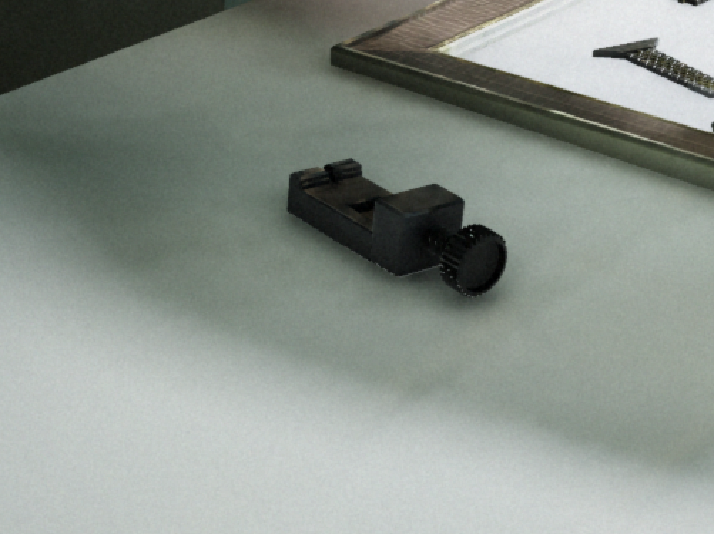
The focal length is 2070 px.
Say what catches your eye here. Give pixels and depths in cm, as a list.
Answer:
- watch band [691, 76]: 76.5 cm

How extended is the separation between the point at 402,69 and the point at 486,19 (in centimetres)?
7.0

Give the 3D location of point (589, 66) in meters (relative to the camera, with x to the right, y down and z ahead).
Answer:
(0.087, -0.075, 0.775)

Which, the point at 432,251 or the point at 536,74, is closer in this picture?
the point at 432,251

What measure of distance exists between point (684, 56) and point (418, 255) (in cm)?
22.6

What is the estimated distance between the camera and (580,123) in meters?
0.708

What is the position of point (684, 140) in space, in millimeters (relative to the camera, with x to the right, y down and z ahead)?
(111, -43, 701)

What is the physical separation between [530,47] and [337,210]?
19.2 centimetres

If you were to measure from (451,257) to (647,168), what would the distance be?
13.3 centimetres

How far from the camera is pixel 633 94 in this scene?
751 millimetres

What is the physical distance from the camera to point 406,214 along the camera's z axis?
23.59 inches

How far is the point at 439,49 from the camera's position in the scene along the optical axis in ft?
2.510

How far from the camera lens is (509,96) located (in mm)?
728

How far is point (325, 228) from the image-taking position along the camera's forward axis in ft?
2.064

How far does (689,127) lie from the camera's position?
2.332 feet

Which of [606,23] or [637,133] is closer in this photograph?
[637,133]

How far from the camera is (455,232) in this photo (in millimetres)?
615
